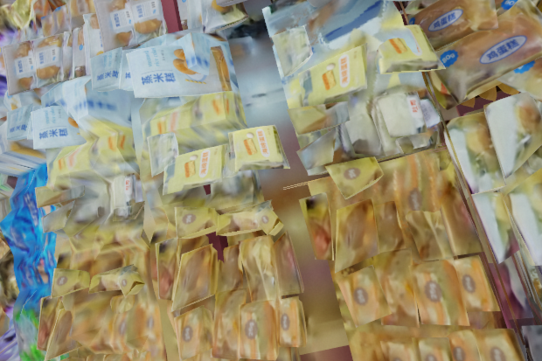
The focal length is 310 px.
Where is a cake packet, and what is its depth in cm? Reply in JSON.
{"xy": [528, 128], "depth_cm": 44.9}
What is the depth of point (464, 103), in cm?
56.3
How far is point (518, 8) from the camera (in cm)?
45.8
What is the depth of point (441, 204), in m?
0.481
